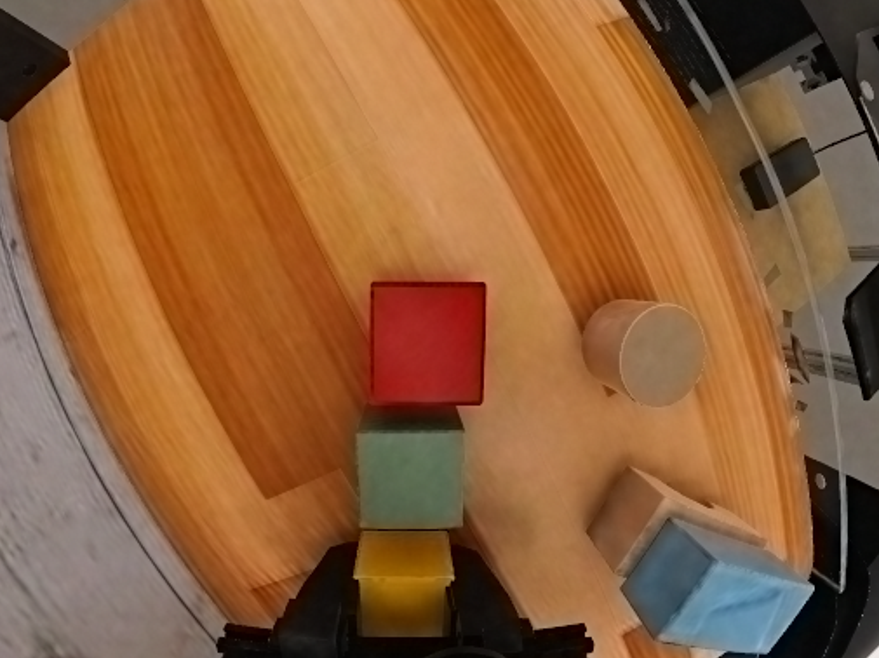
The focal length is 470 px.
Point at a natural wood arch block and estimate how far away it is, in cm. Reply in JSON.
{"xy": [625, 528], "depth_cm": 12.7}
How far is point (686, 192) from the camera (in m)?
0.140
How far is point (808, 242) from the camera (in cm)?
50.0
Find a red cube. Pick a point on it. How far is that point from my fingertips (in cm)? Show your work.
Where the fingertips would meet: pixel (404, 572), depth ≈ 14.1 cm
Red cube: pixel (437, 319), depth ≈ 11.4 cm
Ahead = object depth - fingertip depth = 11.4 - 14.1 = -2.7 cm
Right of the fingertips ≈ 0.8 cm
Down from the fingertips ≈ -8.6 cm
Distance = √(ahead² + right² + down²) = √((-2.7)² + 0.8² + (-8.6)²) = 9.0 cm
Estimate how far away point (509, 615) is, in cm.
10.0
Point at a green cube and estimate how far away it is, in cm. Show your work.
Location: (425, 484)
Opposite edges: (357, 465), (464, 465)
Size in the image = 464 - 357 = 107 px
Actual size ≈ 2.8 cm
Depth = focal length × actual size / size in the image = 470 × 2.8 / 107 = 12.3 cm
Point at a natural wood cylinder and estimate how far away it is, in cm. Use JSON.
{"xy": [622, 352], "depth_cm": 11.3}
